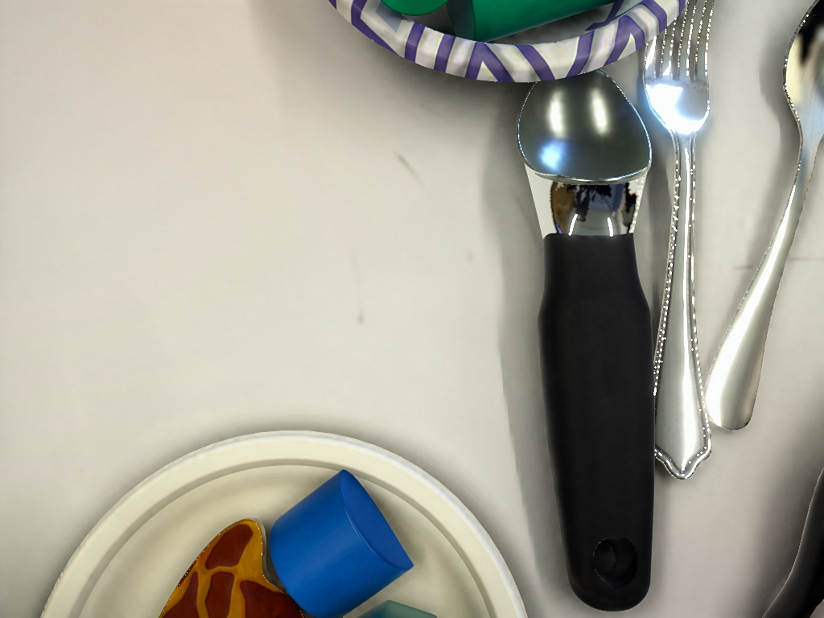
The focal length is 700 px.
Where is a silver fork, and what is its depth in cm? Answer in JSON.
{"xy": [681, 105], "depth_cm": 25.7}
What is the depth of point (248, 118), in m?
0.260
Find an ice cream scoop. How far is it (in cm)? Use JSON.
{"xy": [599, 345], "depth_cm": 21.5}
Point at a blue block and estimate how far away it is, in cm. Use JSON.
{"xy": [340, 557], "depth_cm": 20.0}
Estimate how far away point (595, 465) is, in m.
0.210
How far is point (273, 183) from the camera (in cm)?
25.4
